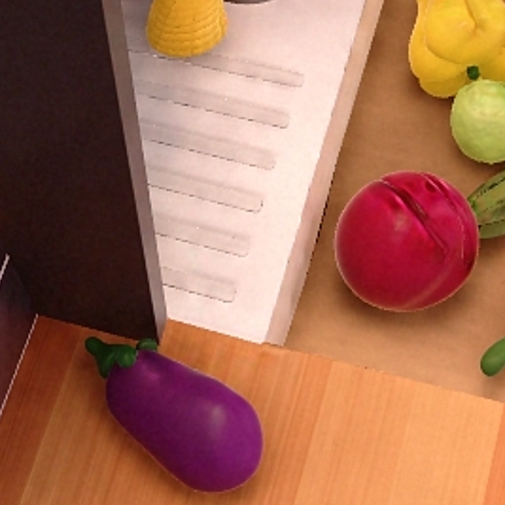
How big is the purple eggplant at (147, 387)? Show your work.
True size ~ 7.6 cm
Edges: (85, 338), (255, 474)
Size in the image = sqrt((255 - 85)**2 + (474 - 338)**2) = 218 px
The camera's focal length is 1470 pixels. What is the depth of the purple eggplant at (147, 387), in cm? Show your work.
Depth = focal length * true size / size in the image = 1470 * 7.6 / 218 = 51.2 cm
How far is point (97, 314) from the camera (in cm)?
50.1
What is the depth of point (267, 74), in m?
0.558
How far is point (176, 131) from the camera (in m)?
0.549
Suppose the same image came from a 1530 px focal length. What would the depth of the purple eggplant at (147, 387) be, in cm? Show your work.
Depth = focal length * true size / size in the image = 1530 * 7.6 / 218 = 53.3 cm
